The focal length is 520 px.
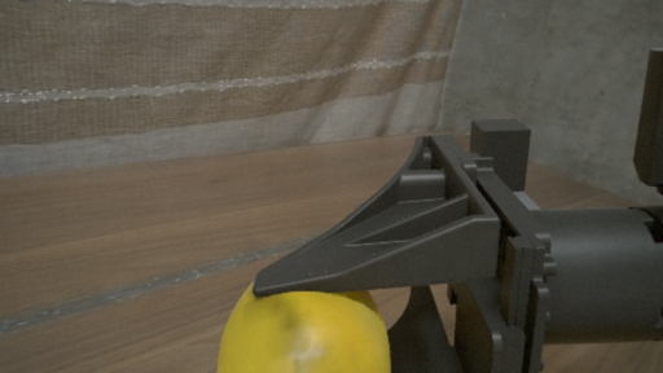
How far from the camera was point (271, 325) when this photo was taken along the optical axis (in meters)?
0.16

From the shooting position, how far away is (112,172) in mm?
640

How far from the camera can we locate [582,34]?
34.54 inches

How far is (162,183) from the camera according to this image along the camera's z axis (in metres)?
0.64

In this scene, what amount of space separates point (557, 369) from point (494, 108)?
0.68m

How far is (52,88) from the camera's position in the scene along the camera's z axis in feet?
1.91

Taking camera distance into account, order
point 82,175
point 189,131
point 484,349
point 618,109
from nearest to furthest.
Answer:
1. point 484,349
2. point 82,175
3. point 189,131
4. point 618,109

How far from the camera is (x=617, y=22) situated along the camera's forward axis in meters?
0.83

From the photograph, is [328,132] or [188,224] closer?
[188,224]

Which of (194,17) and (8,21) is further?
(194,17)

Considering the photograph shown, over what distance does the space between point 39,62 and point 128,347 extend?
35.8 centimetres

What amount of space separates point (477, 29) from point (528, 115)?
206 millimetres

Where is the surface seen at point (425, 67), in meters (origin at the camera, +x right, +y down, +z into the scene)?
(0.181, -0.228, 1.001)

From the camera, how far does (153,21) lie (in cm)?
62.5

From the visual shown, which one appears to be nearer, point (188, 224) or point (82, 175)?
point (188, 224)

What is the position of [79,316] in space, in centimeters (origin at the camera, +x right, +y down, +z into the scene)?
(-19.1, 9.8, 39.3)

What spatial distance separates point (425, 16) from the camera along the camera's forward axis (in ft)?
3.04

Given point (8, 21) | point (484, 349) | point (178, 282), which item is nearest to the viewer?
point (484, 349)

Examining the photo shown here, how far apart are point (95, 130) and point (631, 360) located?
617mm

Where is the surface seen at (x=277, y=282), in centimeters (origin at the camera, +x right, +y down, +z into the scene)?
(-1.7, 3.1, 16.7)

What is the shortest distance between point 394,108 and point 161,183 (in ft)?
1.65

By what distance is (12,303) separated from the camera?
1.294 ft

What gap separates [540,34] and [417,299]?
81.2 centimetres
